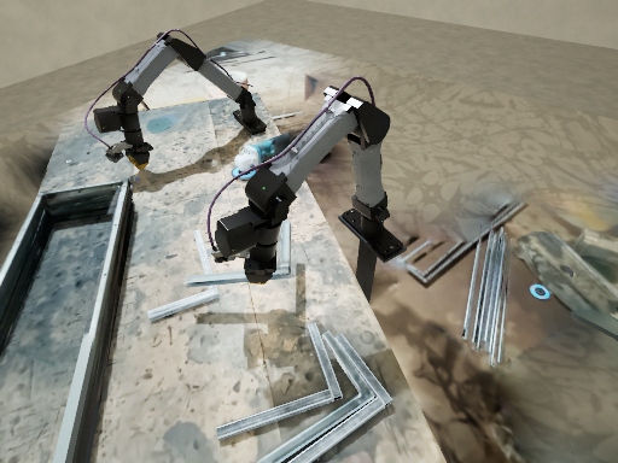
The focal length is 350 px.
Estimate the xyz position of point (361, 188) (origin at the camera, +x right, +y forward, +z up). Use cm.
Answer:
(12.6, 84.2, 10.3)

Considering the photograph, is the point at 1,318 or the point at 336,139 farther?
the point at 1,318

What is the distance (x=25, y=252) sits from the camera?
0.923 m

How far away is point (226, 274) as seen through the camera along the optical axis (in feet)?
2.686

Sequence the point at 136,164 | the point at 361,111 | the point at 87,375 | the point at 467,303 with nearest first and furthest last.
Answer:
the point at 361,111 < the point at 87,375 < the point at 136,164 < the point at 467,303

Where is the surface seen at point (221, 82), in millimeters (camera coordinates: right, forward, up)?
(-321, 1286, 546)

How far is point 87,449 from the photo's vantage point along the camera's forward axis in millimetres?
646

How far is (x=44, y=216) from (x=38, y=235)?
63 mm

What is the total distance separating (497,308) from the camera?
1646mm

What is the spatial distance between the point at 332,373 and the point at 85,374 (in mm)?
476

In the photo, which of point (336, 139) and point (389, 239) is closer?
point (336, 139)

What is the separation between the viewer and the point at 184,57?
3.707ft

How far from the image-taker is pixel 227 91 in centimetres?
132.0

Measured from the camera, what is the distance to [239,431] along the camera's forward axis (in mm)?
660

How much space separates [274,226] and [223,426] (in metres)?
0.392

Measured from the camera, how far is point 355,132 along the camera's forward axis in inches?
27.68

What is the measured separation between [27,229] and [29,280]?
136mm

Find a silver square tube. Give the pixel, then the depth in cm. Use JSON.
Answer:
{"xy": [198, 300], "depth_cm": 86.8}
